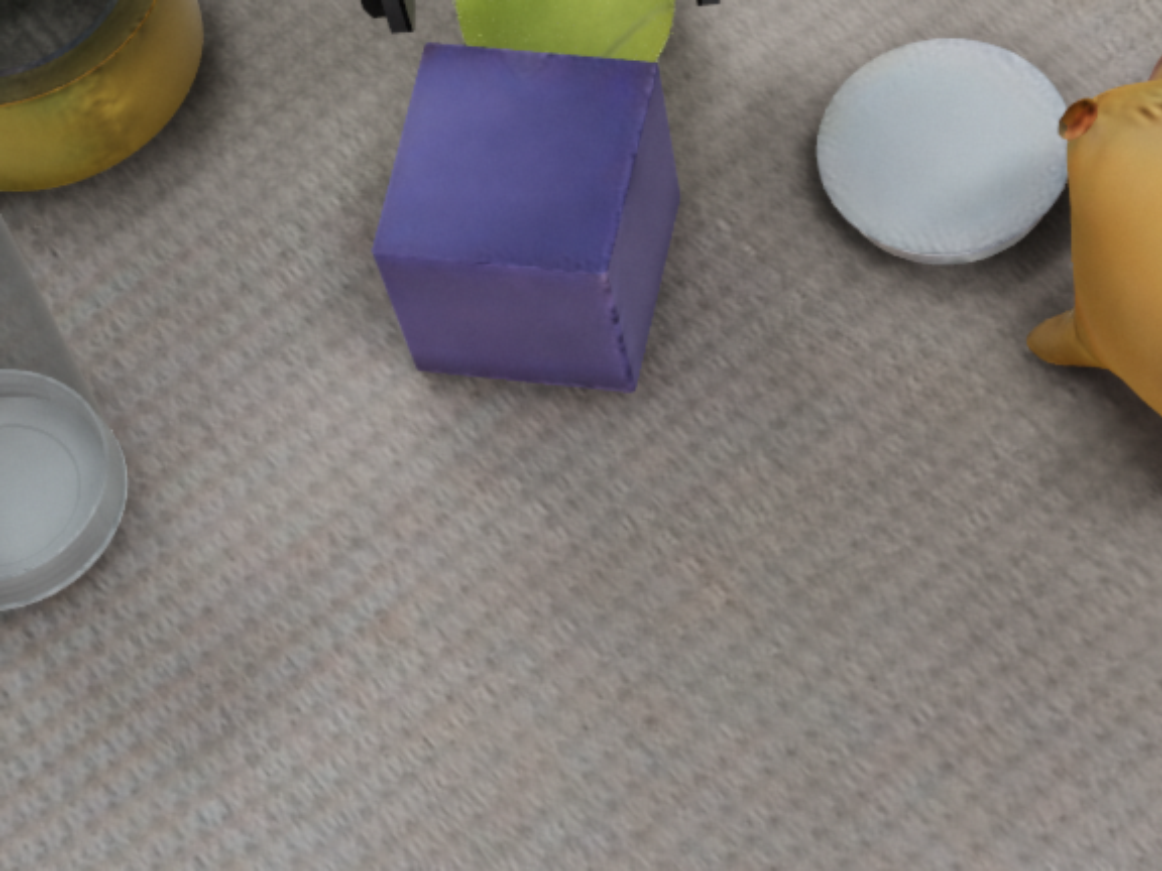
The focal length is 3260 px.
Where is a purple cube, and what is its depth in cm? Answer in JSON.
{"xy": [469, 246], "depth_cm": 90.4}
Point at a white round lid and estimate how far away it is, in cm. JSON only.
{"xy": [916, 138], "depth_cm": 97.9}
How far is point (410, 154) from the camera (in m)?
0.922
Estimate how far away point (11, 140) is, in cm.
98.5
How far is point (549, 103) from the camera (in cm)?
92.7
